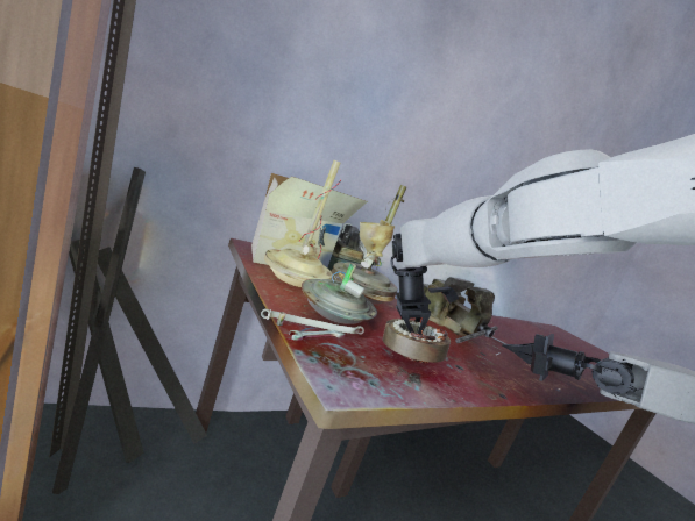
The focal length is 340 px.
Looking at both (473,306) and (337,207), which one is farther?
(337,207)

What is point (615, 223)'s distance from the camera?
28.1cm

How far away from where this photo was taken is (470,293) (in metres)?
1.006

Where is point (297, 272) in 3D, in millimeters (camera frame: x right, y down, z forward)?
(-136, 34, 922)

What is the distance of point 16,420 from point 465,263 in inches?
32.56

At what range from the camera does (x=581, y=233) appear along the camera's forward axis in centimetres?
30.0

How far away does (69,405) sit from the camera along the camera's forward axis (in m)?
1.109

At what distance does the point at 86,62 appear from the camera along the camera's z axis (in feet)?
1.608

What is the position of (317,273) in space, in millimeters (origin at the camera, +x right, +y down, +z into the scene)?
(-86, 39, 974)

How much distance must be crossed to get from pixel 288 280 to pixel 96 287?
0.707m

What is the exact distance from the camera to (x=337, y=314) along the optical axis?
764 mm

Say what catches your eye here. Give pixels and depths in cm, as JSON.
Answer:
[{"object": "cream fan motor", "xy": [305, 259], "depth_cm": 98.7}, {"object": "slotted metal angle bar", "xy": [98, 188], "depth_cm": 102.6}, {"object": "dark metal bar", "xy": [98, 325], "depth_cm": 104.5}, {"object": "brown motor stator", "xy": [412, 347], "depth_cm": 68.6}, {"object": "brown wooden door", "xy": [32, 359], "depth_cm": 58.7}, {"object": "dark leaning board", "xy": [112, 376], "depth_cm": 114.4}]

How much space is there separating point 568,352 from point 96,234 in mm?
1332

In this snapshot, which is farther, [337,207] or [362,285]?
[337,207]

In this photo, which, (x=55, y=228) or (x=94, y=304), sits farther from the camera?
(x=94, y=304)

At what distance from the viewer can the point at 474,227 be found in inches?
18.04

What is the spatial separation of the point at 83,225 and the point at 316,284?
2.431 ft

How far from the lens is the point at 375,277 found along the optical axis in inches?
41.24
